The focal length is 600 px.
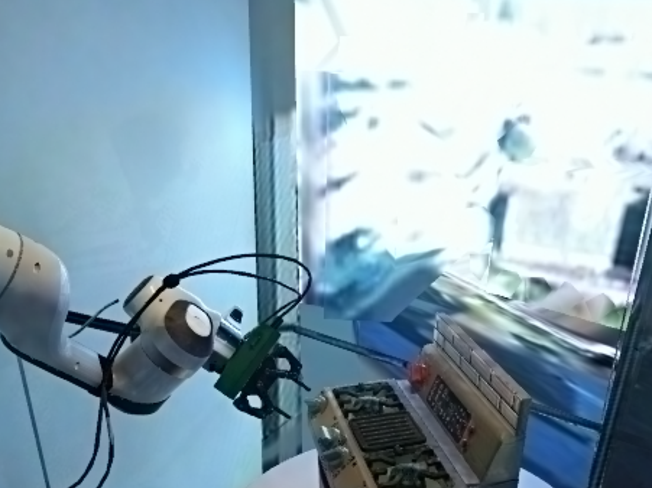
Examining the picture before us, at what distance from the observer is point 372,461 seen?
95.8cm

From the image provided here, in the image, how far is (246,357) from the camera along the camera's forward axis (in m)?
0.975

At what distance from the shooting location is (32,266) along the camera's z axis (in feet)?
2.455

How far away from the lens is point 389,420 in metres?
1.081

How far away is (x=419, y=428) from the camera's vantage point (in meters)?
1.047

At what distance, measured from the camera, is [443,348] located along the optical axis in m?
1.170

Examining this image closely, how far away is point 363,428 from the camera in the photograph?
105.7 centimetres
